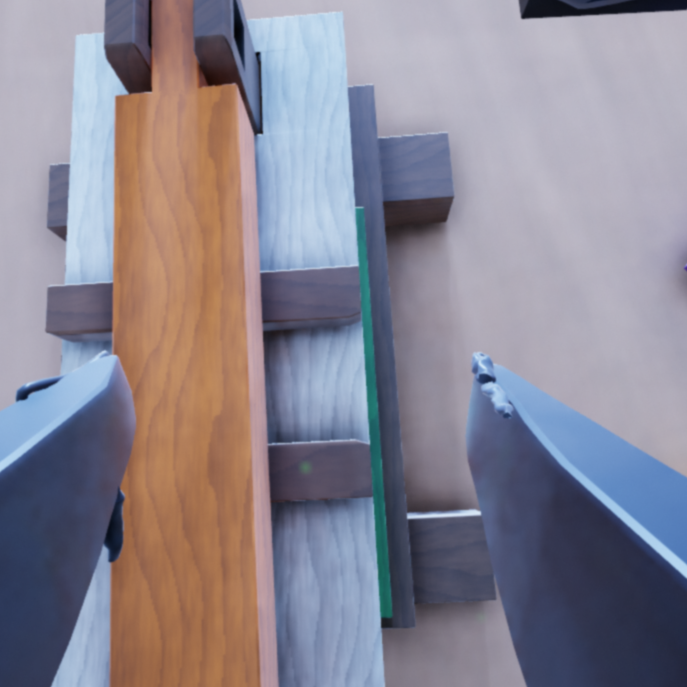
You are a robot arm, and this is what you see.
Prompt: Which has the larger distance to the camera, the surface at (686, 375) or the surface at (130, 283)?
Response: The surface at (686, 375).

Prompt: How far away from the viewer does the surface at (482, 158) sit?
Response: 23.5 cm.

Prompt: Need to know the nearer one: the surface at (186, 552) or the surface at (475, 392).
Response: The surface at (475, 392).

Prompt: For this image, determine the depth of the surface at (249, 46).
Response: 14.9 cm.

Prompt: Straight-line distance, the surface at (475, 392) to the surface at (186, 552)?
Response: 6.3 cm.

